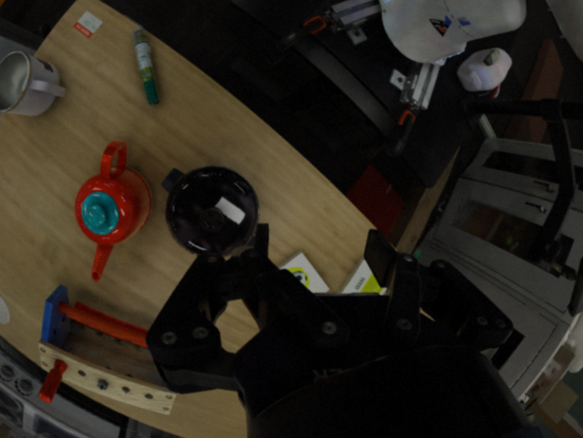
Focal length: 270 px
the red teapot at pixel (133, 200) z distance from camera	295 mm.
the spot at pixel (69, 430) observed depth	367 mm.
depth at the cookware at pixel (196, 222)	324 mm.
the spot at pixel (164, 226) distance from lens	383 mm.
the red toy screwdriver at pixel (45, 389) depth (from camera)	199 mm.
